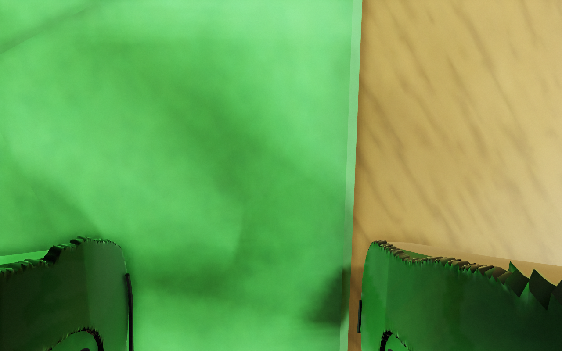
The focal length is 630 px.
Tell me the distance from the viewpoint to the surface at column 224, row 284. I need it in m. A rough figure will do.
~0.08 metres
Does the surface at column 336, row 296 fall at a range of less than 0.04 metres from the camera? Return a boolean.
false
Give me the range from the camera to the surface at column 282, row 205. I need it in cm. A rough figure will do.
~8 centimetres
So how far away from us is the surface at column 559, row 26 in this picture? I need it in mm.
~73 millimetres
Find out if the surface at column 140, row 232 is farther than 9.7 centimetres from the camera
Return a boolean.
false
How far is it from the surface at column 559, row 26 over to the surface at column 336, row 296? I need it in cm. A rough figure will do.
~4 centimetres
